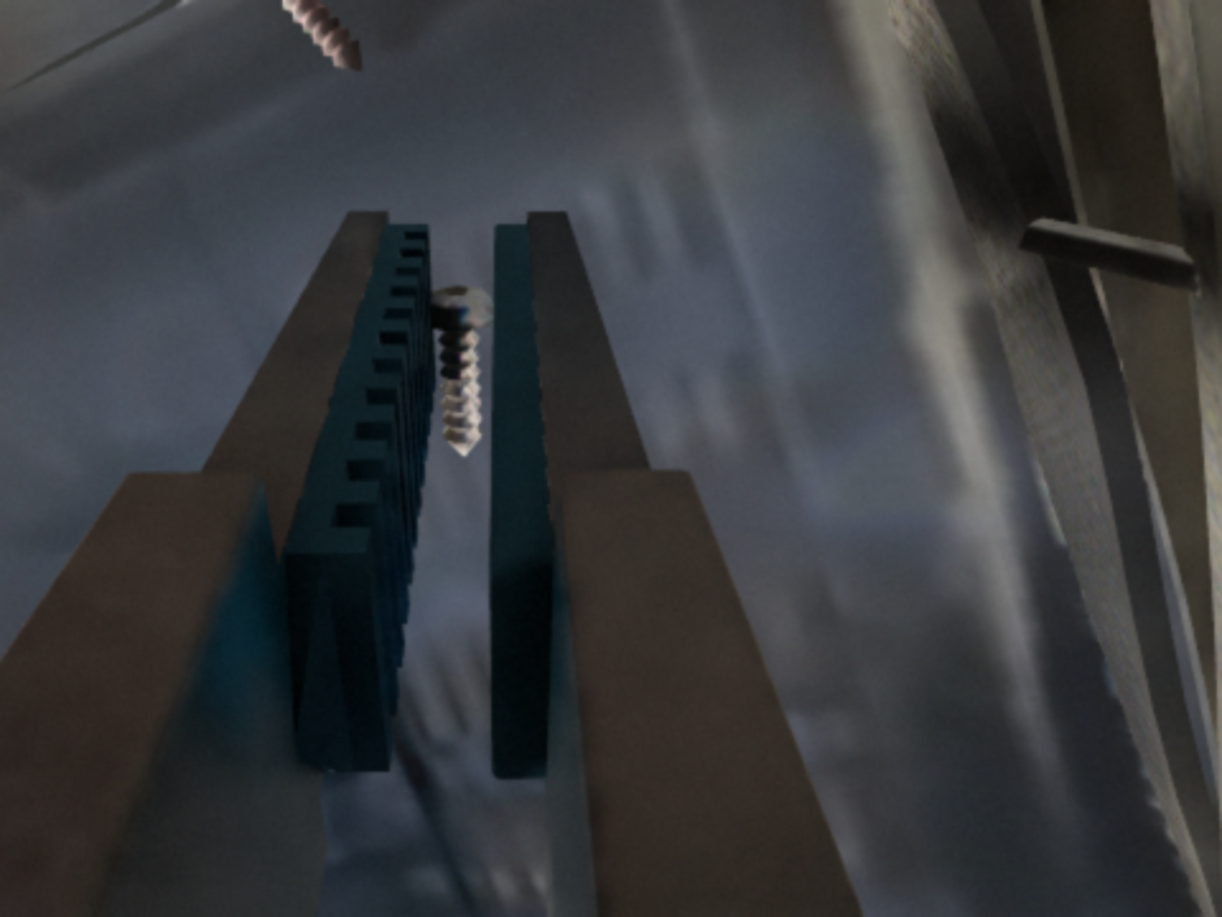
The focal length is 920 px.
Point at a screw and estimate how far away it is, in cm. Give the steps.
Position in the image: (462, 385)
Edges: (462, 285), (462, 455)
Span in pixels = 455 - 285 = 170 px
Actual span ≈ 1.7 cm
Depth = focal length * actual span / span in pixels = 920 * 1.7 / 170 = 9.2 cm
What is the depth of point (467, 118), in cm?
10.9
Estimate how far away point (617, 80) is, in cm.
10.2
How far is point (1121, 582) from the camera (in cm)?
7.9
